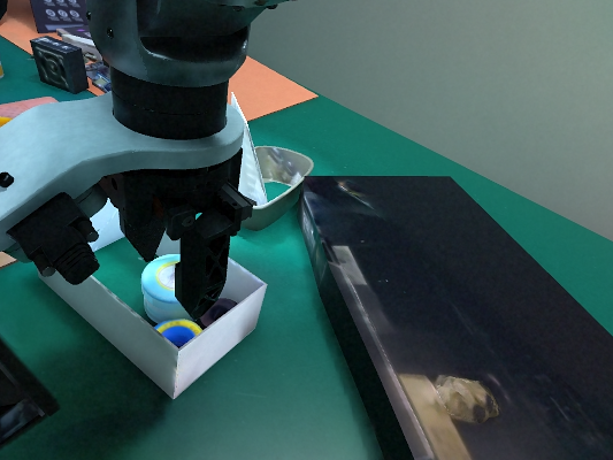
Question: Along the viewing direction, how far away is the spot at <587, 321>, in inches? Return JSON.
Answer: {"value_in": 15.5}

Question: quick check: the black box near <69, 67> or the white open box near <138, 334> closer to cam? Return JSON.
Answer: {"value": "white open box"}

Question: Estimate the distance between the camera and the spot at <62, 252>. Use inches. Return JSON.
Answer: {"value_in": 5.8}

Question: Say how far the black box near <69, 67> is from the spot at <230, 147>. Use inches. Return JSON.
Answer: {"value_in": 20.4}

